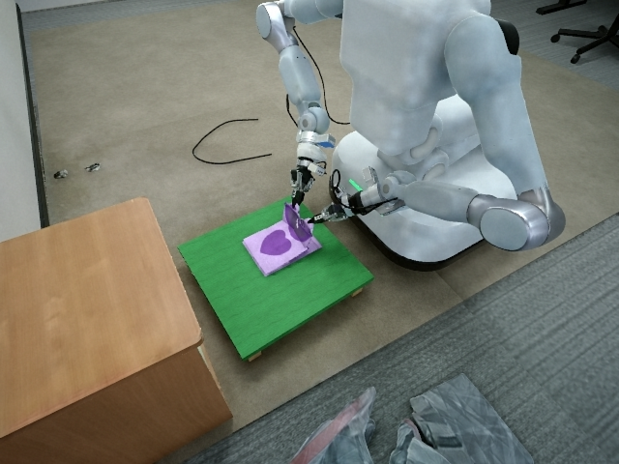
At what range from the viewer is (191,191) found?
1.49m

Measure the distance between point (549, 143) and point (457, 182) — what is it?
98.8cm

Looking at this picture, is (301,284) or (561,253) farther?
(561,253)

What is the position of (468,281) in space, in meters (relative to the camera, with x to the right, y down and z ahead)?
(0.538, 0.169, 1.213)

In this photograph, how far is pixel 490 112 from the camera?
2.158ft

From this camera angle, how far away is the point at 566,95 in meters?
2.10

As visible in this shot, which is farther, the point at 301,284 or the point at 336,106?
the point at 336,106

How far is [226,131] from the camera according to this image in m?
1.79

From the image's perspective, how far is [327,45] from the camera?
99.71 inches

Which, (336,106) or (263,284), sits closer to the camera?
(263,284)

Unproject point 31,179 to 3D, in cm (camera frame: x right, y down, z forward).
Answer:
(-109.1, -20.7, 140.7)

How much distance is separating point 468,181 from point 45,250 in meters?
1.14

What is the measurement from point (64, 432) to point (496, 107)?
0.91 metres

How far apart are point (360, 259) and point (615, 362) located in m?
0.80

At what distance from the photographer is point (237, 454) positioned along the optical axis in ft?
2.89

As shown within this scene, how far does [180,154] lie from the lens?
166.4cm

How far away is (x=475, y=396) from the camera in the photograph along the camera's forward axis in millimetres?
962

